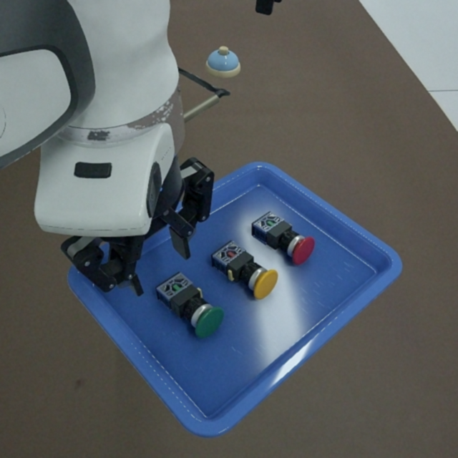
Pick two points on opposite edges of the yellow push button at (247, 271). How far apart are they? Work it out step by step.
True span ≈ 8.2 cm
Edge pixels: (216, 250), (272, 289)
Span in pixels = √((272 - 216)² + (289 - 250)²) = 68 px
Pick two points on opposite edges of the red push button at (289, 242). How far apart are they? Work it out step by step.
True span ≈ 8.2 cm
Edge pixels: (256, 220), (310, 255)
Span in pixels = √((310 - 256)² + (255 - 220)²) = 64 px
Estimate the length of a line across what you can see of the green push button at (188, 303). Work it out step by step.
True span ≈ 8.1 cm
Edge pixels: (164, 281), (217, 329)
Span in pixels = √((217 - 164)² + (329 - 281)²) = 72 px
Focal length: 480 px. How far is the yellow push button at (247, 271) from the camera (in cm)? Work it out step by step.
Distance = focal length · true span / span in pixels = 480 · 8.2 / 68 = 57.9 cm
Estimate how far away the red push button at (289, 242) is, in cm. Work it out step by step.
Distance = focal length · true span / span in pixels = 480 · 8.2 / 64 = 61.5 cm
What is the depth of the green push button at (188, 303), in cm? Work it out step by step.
Distance = focal length · true span / span in pixels = 480 · 8.1 / 72 = 54.0 cm
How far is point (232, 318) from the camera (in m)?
0.548
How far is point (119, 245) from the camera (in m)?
0.409
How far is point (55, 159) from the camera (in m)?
0.277
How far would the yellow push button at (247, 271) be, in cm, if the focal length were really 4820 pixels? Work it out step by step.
Distance = focal length · true span / span in pixels = 4820 · 8.2 / 68 = 581.2 cm
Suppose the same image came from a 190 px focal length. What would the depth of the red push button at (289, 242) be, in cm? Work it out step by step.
Distance = focal length · true span / span in pixels = 190 · 8.2 / 64 = 24.3 cm
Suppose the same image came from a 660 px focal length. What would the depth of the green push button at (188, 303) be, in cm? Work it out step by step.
Distance = focal length · true span / span in pixels = 660 · 8.1 / 72 = 74.2 cm
